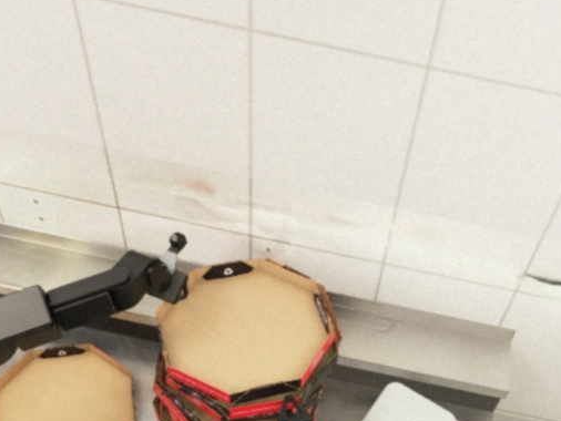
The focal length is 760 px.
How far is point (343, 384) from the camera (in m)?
2.073
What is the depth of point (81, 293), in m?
1.395
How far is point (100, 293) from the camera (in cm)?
140.5
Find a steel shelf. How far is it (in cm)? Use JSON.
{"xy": [437, 355], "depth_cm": 197.4}
